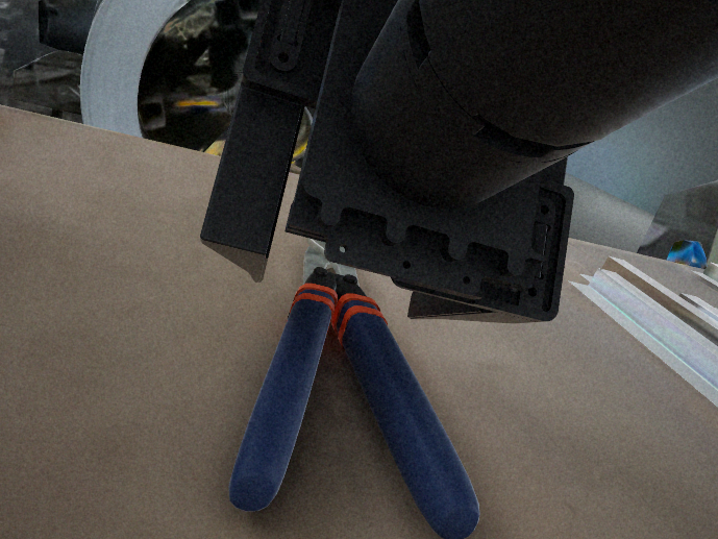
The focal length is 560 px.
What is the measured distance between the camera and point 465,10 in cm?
9.5

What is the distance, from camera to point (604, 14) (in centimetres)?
7.6

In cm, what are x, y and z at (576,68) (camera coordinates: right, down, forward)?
(3.4, -3.2, 8.7)

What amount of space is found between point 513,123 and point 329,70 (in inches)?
2.94

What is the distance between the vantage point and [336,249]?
164 mm

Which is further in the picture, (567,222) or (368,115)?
(567,222)

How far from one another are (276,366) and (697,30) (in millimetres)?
155

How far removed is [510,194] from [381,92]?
0.195ft

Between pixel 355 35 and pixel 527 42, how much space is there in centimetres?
9.1

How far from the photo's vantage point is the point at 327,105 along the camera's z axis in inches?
6.41

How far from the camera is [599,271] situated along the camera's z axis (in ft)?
1.600

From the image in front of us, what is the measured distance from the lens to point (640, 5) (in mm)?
72

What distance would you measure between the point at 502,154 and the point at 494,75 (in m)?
0.026

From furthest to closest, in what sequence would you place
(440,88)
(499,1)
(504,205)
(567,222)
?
(567,222) > (504,205) > (440,88) > (499,1)

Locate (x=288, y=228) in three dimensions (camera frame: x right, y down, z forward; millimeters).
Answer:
(-21, -12, 166)

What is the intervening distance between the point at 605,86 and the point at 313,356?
14.4 cm

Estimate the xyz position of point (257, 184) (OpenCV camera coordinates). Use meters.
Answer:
(-0.032, -0.027, 0.178)

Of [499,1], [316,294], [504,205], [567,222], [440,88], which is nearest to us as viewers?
[499,1]

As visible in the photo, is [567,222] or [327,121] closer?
[327,121]

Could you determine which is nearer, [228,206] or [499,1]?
[499,1]

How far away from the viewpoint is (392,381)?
20.8cm

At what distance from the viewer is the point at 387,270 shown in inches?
6.57

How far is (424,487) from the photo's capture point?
6.77 inches
